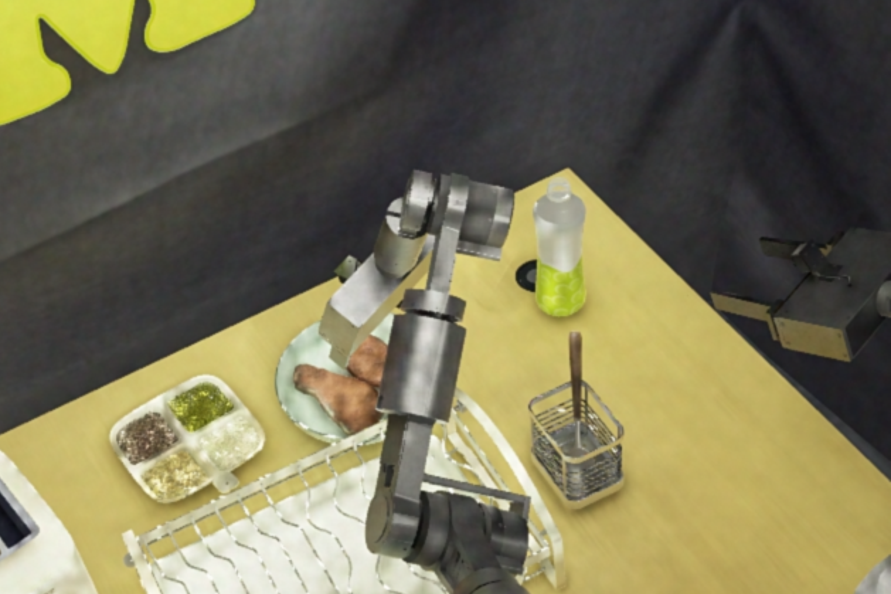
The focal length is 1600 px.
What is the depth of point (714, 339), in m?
1.996
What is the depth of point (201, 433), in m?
1.969
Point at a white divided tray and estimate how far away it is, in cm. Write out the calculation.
Position in the image: (162, 433)
Endpoints: (136, 481), (246, 407)
Size in pixels = sqrt((246 - 136)^2 + (481 - 407)^2) = 133 px
Actual size ≈ 16.4 cm
Depth = focal length * actual size / size in pixels = 1600 * 16.4 / 133 = 197.3 cm
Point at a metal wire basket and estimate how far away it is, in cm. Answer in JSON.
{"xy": [550, 464], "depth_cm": 184.3}
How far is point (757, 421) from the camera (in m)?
1.900
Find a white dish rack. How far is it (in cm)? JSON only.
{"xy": [142, 572], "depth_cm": 169.7}
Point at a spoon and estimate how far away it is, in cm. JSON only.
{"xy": [575, 383], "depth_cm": 183.7}
